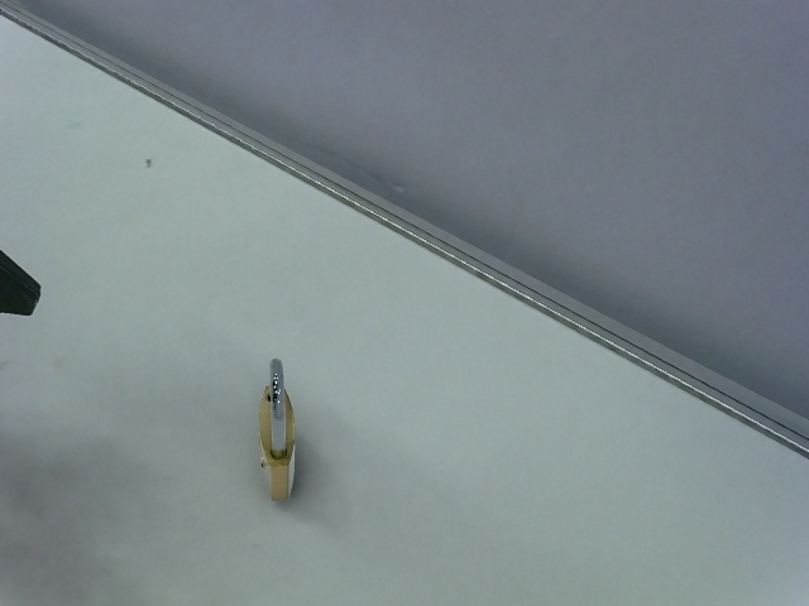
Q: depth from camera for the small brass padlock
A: 11 in.
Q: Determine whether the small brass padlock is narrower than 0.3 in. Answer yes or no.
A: No.
